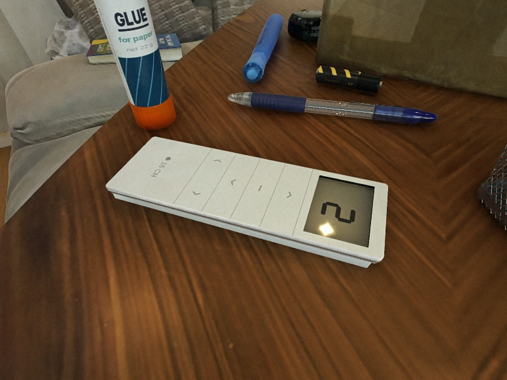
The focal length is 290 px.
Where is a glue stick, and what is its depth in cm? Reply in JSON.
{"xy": [154, 109], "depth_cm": 19.1}
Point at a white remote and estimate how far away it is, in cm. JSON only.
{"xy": [203, 180], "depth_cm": 14.4}
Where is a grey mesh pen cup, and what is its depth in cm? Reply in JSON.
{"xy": [493, 190], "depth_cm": 15.4}
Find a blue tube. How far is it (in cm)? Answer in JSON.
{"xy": [270, 26], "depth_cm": 28.2}
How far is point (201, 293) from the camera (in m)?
0.122
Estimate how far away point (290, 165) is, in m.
0.151
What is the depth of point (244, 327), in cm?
11.2
